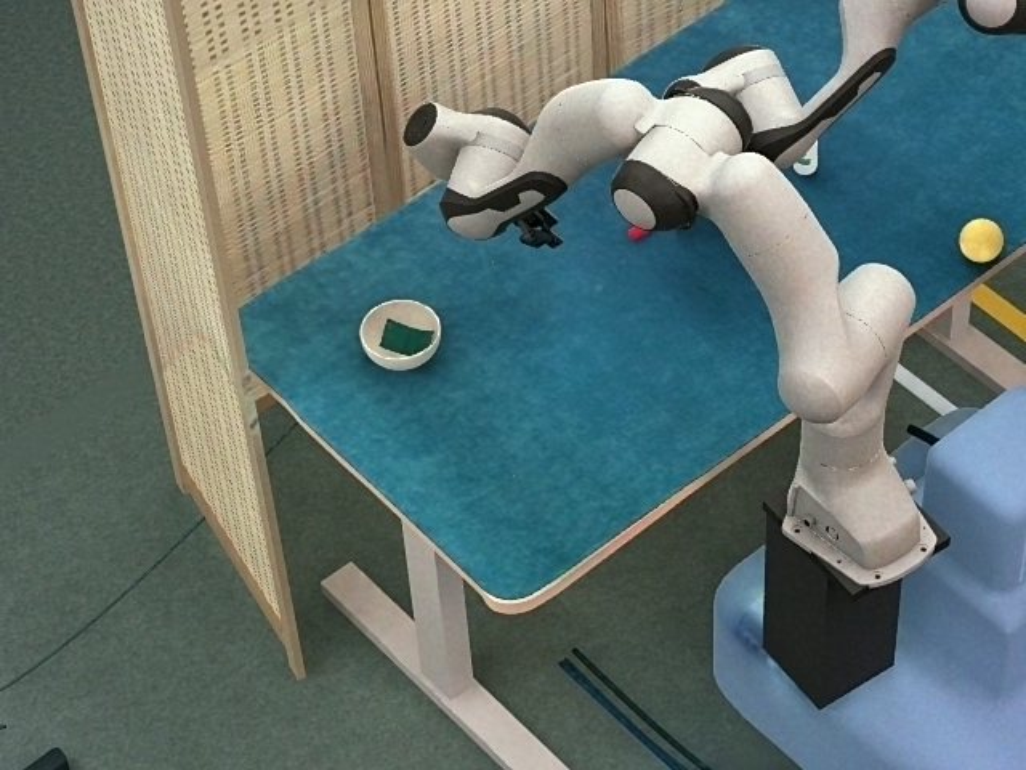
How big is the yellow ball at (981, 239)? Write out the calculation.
Actual size ≈ 6.5 cm
Opposite edges: (981, 218), (981, 261)
Size in the image = 261 - 218 = 43 px
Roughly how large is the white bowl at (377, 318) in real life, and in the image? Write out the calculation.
Actual size ≈ 12.0 cm
Opposite edges: (359, 335), (440, 335)
Size in the image = 440 - 359 = 81 px
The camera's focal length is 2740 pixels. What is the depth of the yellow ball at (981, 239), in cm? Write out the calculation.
Distance = focal length · actual size / size in the image = 2740 · 6.5 / 43 = 414.2 cm
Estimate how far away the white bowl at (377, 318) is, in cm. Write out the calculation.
Distance = focal length · actual size / size in the image = 2740 · 12.0 / 81 = 405.9 cm
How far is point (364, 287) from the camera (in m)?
4.16
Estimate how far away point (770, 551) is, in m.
3.93
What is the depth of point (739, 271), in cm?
414.6
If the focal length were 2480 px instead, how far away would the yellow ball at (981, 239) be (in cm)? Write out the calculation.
Distance = focal length · actual size / size in the image = 2480 · 6.5 / 43 = 374.9 cm
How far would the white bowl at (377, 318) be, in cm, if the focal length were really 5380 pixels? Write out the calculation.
Distance = focal length · actual size / size in the image = 5380 · 12.0 / 81 = 797.0 cm
